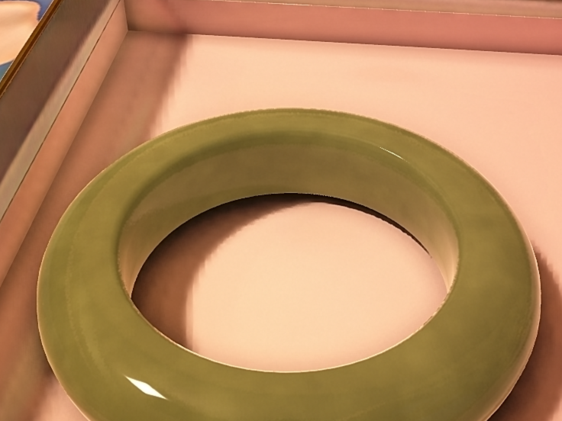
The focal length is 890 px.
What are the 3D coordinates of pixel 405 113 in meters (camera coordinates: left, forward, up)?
(-0.028, 0.201, 0.022)

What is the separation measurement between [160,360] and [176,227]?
47mm

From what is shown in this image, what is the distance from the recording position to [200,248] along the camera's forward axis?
0.555ft

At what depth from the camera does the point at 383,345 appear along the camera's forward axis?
15.1 cm

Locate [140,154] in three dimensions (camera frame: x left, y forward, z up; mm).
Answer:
(26, 164, 10)

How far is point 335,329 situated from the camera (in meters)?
0.15

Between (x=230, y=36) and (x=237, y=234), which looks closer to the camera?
(x=237, y=234)

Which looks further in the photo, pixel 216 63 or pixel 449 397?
pixel 216 63

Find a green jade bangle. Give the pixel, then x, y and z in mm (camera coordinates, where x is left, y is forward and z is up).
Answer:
(119, 351), at (23, 129, -20)

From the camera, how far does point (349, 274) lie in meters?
0.16

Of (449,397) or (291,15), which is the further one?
(291,15)

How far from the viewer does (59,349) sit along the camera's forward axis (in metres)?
0.13

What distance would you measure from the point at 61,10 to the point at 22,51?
20mm

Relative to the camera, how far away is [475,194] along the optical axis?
153mm

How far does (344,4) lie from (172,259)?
3.39 inches

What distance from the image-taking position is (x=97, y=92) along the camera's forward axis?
209mm

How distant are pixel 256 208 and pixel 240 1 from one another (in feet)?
0.22

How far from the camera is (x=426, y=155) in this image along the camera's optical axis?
6.36 inches
